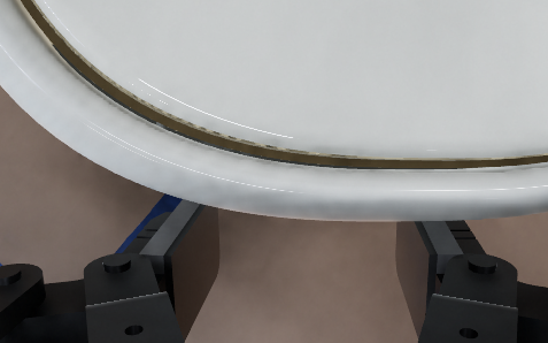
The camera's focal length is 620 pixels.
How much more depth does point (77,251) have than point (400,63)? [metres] 0.126
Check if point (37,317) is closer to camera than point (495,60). no
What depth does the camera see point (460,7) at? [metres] 0.080
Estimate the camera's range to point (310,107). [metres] 0.076
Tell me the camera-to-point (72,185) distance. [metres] 0.205
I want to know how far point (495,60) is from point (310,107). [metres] 0.026
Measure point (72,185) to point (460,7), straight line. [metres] 0.156
